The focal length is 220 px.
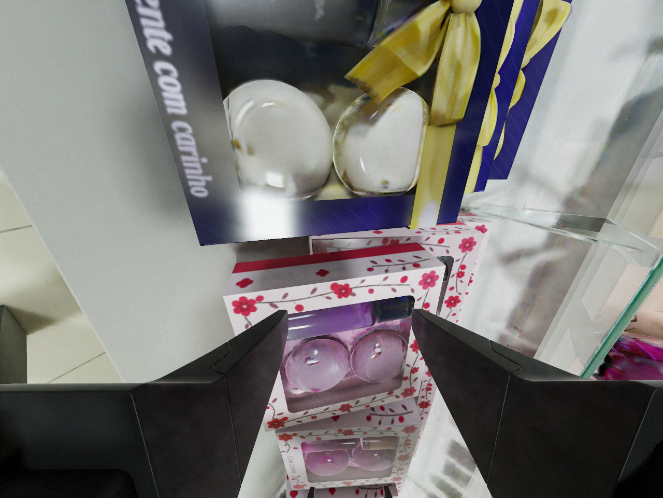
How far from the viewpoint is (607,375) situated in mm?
186

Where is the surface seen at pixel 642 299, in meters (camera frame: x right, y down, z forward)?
(0.229, 0.037, 0.158)

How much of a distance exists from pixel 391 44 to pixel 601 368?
30.1 cm

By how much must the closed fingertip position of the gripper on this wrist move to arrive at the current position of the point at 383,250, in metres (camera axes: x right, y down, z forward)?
(0.038, -0.033, 0.090)

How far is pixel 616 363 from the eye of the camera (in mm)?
181

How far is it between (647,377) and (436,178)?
23.6cm

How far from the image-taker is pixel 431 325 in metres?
0.085

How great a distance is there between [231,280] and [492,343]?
15.4cm

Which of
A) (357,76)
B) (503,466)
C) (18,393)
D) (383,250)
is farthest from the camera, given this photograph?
(383,250)

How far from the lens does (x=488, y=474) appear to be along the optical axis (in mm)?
61

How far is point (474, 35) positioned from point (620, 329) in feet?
0.789

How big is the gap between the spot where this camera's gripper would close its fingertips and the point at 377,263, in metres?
0.078

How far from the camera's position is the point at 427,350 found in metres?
0.089

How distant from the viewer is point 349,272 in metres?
0.164

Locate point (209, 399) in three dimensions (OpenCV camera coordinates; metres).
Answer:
(-0.027, 0.033, 0.048)

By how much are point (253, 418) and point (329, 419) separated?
0.760ft

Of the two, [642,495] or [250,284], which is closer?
[642,495]

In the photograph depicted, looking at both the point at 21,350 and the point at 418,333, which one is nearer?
the point at 418,333

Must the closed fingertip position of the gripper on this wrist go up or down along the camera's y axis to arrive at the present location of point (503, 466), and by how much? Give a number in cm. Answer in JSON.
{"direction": "down", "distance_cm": 2.1}

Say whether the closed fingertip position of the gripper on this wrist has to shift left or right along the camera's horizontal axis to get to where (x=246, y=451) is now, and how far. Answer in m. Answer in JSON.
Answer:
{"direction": "left", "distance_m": 0.034}

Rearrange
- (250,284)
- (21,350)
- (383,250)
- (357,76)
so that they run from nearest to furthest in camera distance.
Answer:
(357,76), (250,284), (383,250), (21,350)

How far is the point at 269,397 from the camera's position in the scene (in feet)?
0.261

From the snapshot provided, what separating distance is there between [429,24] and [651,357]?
0.292 m

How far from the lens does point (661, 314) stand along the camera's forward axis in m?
0.188

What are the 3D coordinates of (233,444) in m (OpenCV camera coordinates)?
(-0.026, 0.052, 0.057)

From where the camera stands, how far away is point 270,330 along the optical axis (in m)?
0.080

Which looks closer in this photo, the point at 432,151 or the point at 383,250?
the point at 432,151
